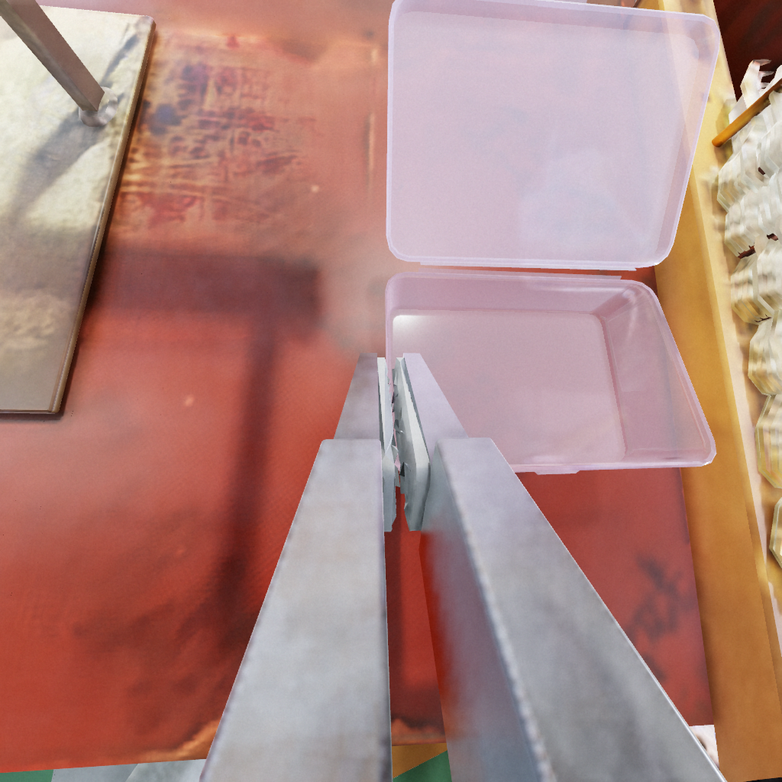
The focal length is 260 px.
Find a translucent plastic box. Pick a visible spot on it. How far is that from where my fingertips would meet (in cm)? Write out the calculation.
Where the fingertips would meet: pixel (389, 380), depth ≈ 7.3 cm
Translucent plastic box: pixel (472, 82), depth ≈ 7.1 cm
Ahead = object depth − fingertip depth = 7.1 − 7.3 = -0.2 cm
Right of the fingertips ≈ 2.2 cm
Down from the fingertips ≈ -8.1 cm
Distance = √(ahead² + right² + down²) = √((-0.2)² + 2.2² + (-8.1)²) = 8.4 cm
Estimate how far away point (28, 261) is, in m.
0.102
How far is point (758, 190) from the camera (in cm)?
9.9
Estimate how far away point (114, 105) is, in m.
0.118
